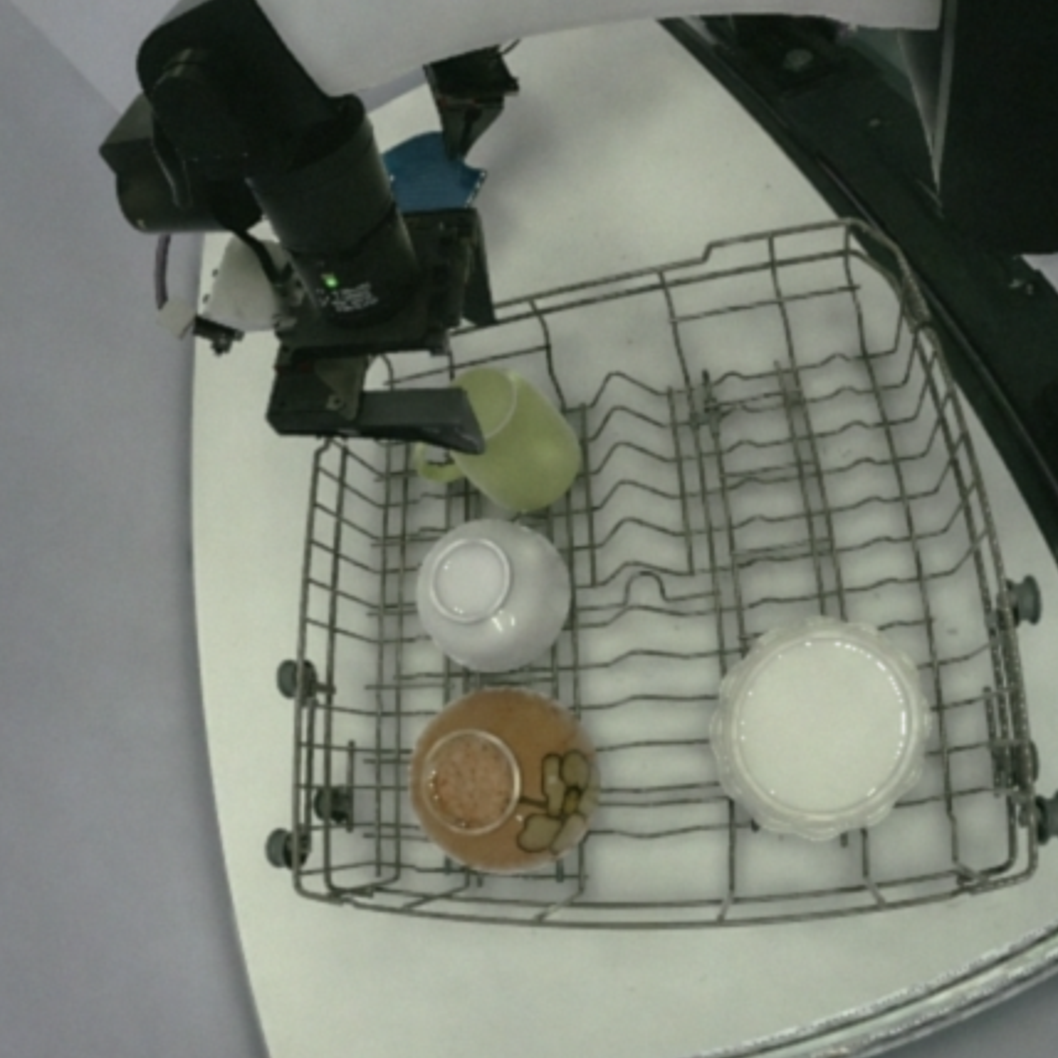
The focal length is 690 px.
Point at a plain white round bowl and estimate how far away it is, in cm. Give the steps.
Location: (488, 606)
Edges: (440, 540), (547, 647)
Size in the image = sqrt((547 - 440)^2 + (647 - 540)^2) = 151 px
Real size: about 10.6 cm
Distance from the camera = focal length * real size / size in the image = 690 * 10.6 / 151 = 48.4 cm
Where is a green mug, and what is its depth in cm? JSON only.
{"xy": [525, 451], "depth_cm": 44.6}
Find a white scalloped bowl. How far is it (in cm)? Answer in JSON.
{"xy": [802, 710], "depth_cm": 35.6}
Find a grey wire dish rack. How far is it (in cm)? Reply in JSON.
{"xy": [280, 854], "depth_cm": 38.6}
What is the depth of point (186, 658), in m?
0.596
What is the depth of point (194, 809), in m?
0.515
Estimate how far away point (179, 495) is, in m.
0.682
